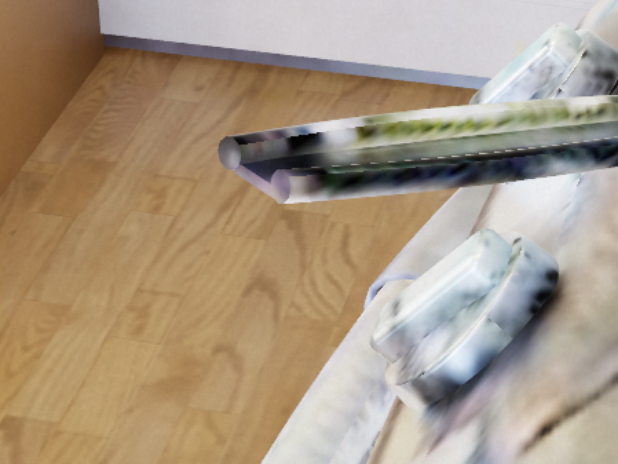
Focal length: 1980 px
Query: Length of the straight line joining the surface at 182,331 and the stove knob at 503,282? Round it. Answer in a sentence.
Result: From the surface at 182,331 to the stove knob at 503,282 it is 1.6 m.
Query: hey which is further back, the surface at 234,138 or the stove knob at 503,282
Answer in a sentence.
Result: In terms of distance to the camera, between the surface at 234,138 and the stove knob at 503,282 the larger belongs to the stove knob at 503,282.
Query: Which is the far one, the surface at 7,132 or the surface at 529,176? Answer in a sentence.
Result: Between the surface at 7,132 and the surface at 529,176, the one lying at greater depth is the surface at 7,132.
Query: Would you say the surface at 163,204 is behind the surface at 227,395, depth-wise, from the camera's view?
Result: Yes
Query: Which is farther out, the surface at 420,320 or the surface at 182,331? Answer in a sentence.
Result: Between the surface at 420,320 and the surface at 182,331, the object deeper in the scene is the surface at 182,331.
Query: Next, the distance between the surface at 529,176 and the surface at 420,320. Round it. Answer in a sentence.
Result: The segment joining the surface at 529,176 and the surface at 420,320 has a length of 0.2 m.
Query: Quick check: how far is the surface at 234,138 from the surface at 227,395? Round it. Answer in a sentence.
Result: The direct distance between the surface at 234,138 and the surface at 227,395 works out to 1.7 m.
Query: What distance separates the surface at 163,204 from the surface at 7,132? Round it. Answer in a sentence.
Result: The distance of the surface at 163,204 from the surface at 7,132 is about 0.2 m.
